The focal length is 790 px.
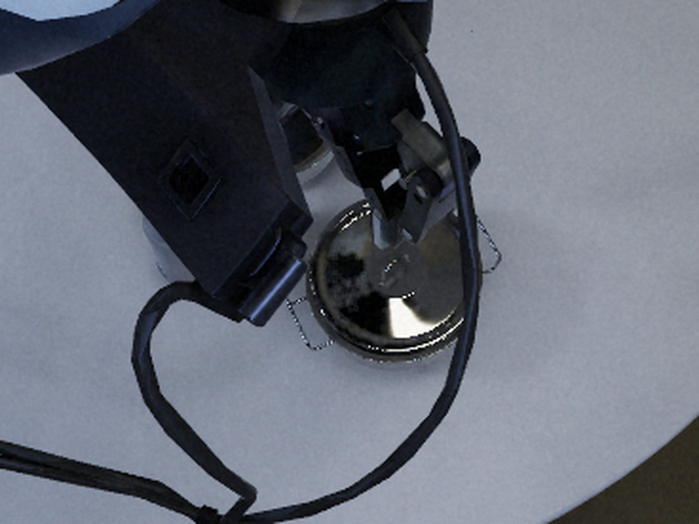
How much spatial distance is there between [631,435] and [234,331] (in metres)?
0.239

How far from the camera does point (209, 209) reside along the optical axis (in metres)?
0.199

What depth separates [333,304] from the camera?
0.443 metres

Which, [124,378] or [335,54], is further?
[124,378]

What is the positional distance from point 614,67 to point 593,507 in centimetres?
77.3

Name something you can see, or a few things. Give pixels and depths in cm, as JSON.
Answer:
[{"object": "silver container", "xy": [348, 348], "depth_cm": 43.0}]

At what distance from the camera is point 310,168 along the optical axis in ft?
1.654

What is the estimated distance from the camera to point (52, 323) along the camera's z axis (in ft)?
1.588

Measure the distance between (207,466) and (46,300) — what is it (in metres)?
0.300

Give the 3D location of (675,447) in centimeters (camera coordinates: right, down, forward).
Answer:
(48.3, 27.5, 116.0)

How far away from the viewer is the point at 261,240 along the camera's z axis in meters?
0.194

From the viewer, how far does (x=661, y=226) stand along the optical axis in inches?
19.64

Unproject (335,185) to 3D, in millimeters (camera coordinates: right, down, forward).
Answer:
(-9, -51, 520)

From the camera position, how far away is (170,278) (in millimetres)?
486

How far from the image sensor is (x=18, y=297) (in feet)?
1.616

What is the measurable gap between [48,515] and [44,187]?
21.3cm

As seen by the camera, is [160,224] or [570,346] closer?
[160,224]

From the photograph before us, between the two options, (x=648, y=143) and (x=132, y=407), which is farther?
(x=648, y=143)
